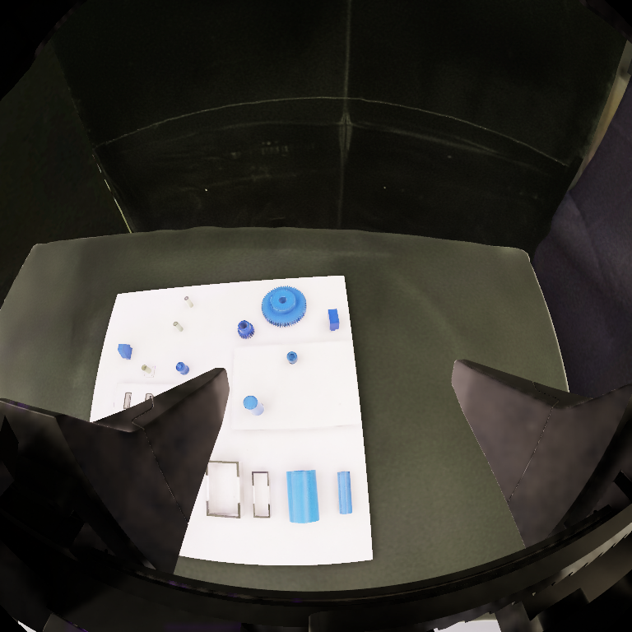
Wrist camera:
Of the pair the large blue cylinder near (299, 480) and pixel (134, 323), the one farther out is pixel (134, 323).
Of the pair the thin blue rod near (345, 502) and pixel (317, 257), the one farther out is pixel (317, 257).
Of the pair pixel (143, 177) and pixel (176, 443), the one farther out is pixel (143, 177).
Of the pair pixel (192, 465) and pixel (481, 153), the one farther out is pixel (481, 153).
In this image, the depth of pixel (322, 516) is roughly 28 cm.
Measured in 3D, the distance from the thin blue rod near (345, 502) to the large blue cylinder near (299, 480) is 6 cm.
